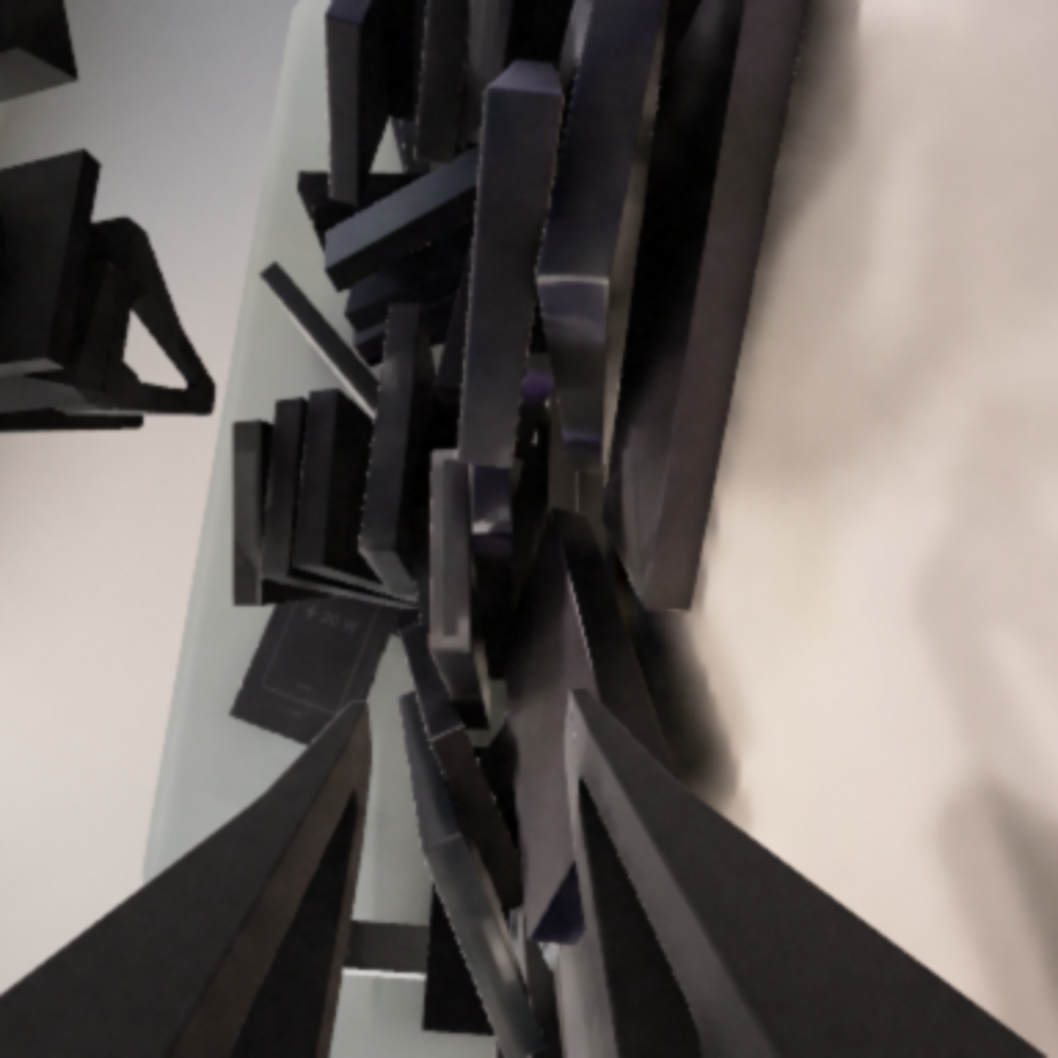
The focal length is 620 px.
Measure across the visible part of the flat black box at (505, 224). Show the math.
True size ≈ 12.4 cm
Edges: (472, 462), (529, 60)
Size in the image = √((529 − 472)² + (462 − 60)²) = 406 px
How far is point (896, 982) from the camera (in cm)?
4.7
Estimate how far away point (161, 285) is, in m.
0.23
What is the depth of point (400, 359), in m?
0.33
